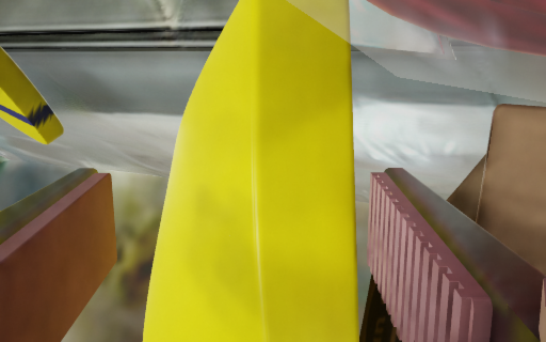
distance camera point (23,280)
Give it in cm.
7.2 cm.
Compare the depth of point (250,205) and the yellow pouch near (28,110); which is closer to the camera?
Point (250,205).
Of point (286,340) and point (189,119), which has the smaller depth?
Point (286,340).
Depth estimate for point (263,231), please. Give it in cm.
10.9 cm.
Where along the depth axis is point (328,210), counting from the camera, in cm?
11.3 cm.
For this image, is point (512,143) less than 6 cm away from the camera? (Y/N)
N.
